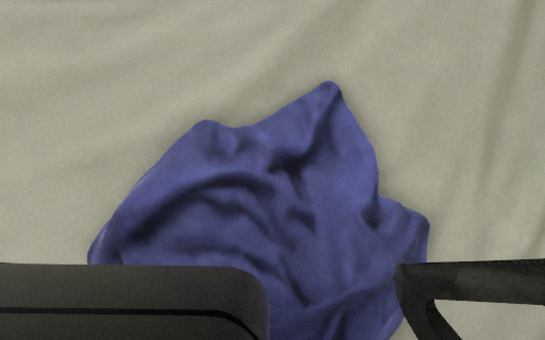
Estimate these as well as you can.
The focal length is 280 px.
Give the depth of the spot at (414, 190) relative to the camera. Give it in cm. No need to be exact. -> Its depth is about 25 cm.
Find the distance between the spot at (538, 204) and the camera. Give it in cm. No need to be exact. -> 25 cm, roughly.
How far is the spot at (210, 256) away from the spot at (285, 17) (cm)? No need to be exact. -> Straight line: 22 cm.
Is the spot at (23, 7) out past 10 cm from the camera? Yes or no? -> yes
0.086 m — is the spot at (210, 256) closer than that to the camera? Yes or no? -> no
